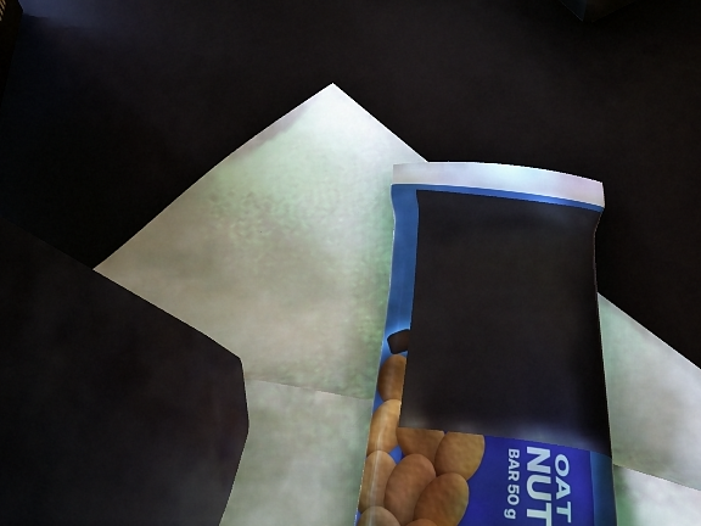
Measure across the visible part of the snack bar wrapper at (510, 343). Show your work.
True size ≈ 4.4 cm
Edges: (382, 343), (602, 343)
Size in the image = 602 - 382 = 220 px
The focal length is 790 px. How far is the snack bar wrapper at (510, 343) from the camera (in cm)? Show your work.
Distance = focal length × true size / size in the image = 790 × 4.4 / 220 = 15.8 cm
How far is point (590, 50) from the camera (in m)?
0.23
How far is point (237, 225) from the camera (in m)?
0.19
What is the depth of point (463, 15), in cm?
23.3
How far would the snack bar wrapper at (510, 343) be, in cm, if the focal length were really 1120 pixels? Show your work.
Distance = focal length × true size / size in the image = 1120 × 4.4 / 220 = 22.4 cm
